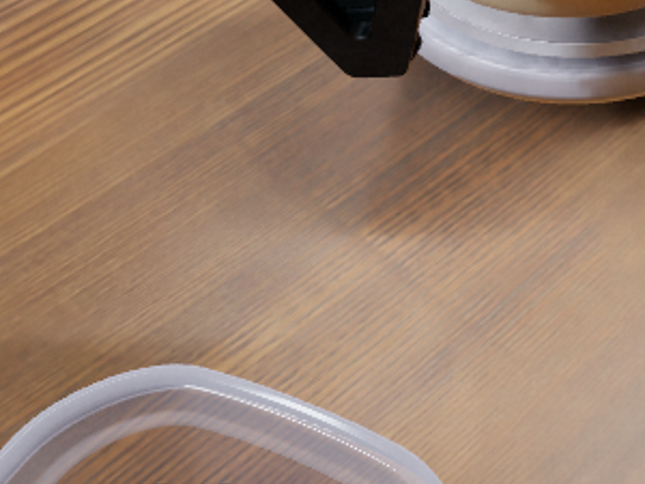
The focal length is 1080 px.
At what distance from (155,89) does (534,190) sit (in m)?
0.16

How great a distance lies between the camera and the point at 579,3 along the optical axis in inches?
13.75

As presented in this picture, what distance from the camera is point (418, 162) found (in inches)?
15.29

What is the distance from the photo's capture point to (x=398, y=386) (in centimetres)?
33.3

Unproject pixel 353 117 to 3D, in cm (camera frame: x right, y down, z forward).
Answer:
(1.2, -4.7, 40.7)

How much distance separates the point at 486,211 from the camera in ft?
1.21

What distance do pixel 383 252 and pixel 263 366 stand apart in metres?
0.06

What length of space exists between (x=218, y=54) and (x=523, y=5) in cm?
13.7

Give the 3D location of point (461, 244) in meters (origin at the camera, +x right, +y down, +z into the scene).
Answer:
(0.047, 0.001, 0.363)

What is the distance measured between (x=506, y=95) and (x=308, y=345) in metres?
0.12

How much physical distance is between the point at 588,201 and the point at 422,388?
91 millimetres

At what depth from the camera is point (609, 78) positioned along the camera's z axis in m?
0.37

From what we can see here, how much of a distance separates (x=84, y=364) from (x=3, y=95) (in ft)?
0.46

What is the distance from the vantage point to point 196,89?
16.82 inches

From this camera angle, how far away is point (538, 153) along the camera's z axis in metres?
0.38

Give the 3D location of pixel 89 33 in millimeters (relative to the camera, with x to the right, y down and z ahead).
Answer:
(-98, -88, 457)

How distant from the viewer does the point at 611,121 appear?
1.275 ft

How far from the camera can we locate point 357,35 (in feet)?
0.80
